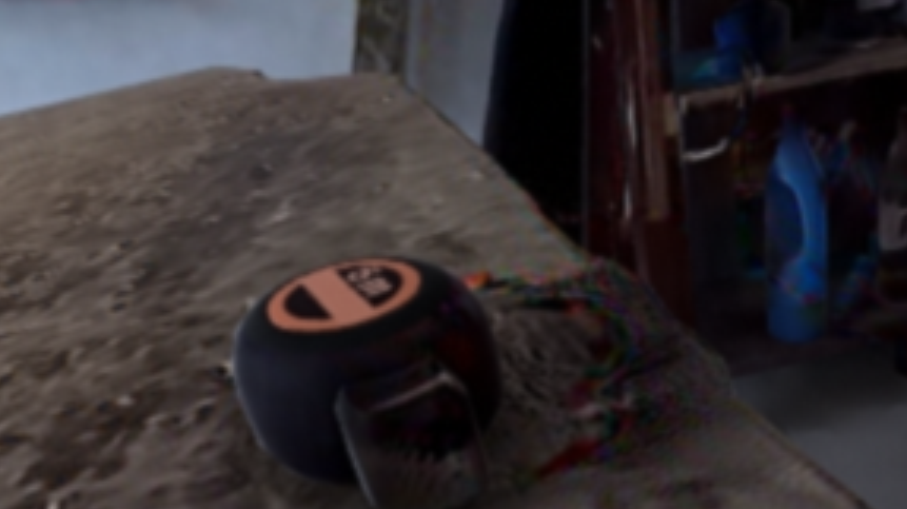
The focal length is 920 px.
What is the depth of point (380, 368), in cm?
20.8
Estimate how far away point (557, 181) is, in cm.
151.0
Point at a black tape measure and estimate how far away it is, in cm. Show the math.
Pixel: (346, 343)
Opposite edges: (237, 390), (502, 390)
Size in the image = 502 - 237 = 265 px
True size ~ 6.5 cm
Distance from the camera = focal length * true size / size in the image = 920 * 6.5 / 265 = 22.6 cm
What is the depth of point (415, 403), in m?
0.194
